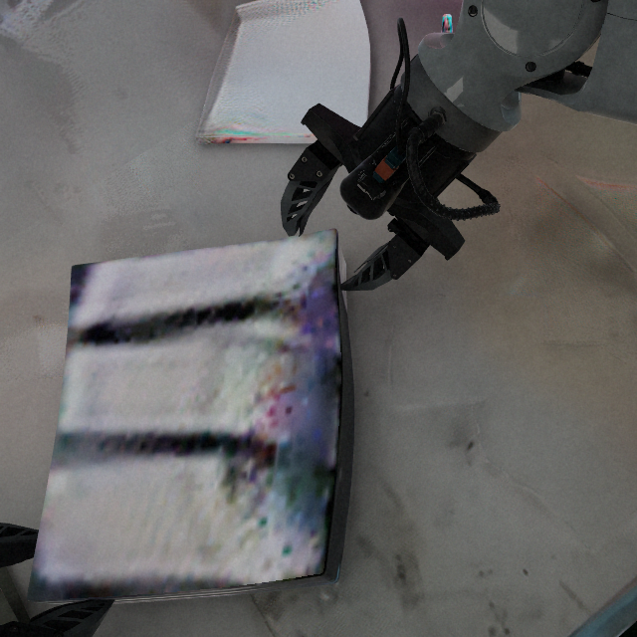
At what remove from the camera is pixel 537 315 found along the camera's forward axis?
0.580 m

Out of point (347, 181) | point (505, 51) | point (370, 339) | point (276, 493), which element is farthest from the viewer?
point (370, 339)

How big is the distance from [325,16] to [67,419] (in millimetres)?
529

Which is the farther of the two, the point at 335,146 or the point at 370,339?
the point at 370,339

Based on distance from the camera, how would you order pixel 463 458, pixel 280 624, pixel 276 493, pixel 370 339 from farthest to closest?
pixel 370 339 > pixel 463 458 > pixel 280 624 > pixel 276 493

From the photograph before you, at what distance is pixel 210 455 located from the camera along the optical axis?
0.484m

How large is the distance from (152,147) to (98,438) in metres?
0.357

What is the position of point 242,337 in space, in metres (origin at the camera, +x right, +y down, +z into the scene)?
(-0.061, 0.015, 0.527)

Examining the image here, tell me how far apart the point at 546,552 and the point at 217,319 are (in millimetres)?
311

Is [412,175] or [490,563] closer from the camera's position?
[412,175]

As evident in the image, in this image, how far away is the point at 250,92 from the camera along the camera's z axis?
715mm

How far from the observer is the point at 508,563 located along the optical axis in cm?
49.6

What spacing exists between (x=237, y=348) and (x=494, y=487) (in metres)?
0.230

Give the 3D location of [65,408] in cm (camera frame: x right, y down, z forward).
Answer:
(-19.3, 6.9, 50.2)

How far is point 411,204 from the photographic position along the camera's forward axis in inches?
18.28

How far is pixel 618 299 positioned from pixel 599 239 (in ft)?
0.204

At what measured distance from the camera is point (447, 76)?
392 millimetres

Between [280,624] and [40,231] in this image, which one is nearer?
[280,624]

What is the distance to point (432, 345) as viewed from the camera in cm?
57.9

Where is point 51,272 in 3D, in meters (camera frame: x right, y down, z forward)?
(-0.268, -0.046, 0.662)

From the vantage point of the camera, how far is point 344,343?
0.527 meters

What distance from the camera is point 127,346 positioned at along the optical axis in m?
0.529

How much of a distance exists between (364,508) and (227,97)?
455 millimetres
